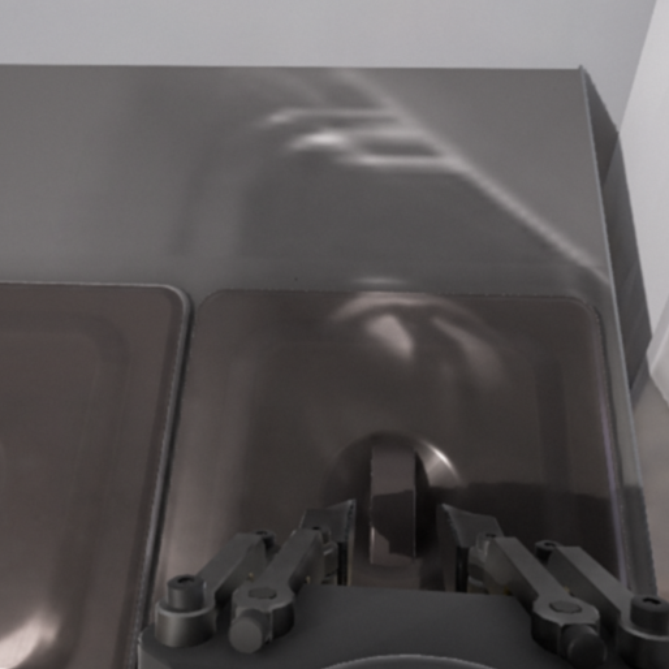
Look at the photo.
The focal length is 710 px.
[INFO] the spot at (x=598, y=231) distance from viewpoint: 0.303 metres
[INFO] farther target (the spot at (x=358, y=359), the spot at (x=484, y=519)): the spot at (x=358, y=359)
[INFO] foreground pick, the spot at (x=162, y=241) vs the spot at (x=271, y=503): the spot at (x=271, y=503)
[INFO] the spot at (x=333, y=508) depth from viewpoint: 0.205 metres
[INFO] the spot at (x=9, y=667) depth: 0.224 metres
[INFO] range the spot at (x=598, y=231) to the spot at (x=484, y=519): 0.161 metres
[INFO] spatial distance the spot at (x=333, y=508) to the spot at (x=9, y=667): 0.119 metres
